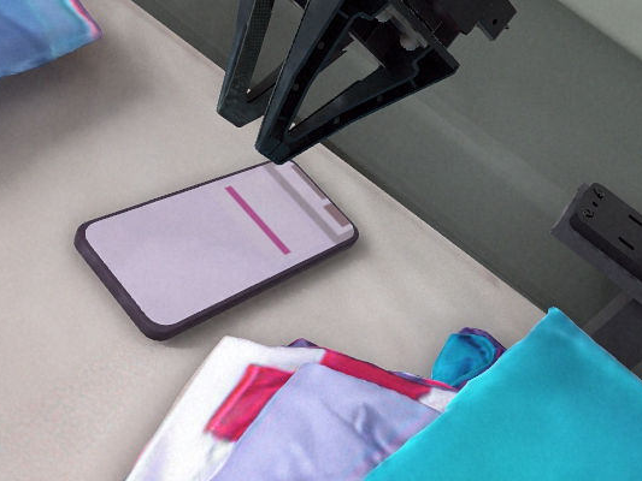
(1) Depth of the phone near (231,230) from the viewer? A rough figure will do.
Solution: 45 cm
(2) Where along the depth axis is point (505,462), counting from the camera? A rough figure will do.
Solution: 37 cm
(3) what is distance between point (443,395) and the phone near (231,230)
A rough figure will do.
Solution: 15 cm
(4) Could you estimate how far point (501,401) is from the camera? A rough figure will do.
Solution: 39 cm
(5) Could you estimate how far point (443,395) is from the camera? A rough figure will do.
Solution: 40 cm
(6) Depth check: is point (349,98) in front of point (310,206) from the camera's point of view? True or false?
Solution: true
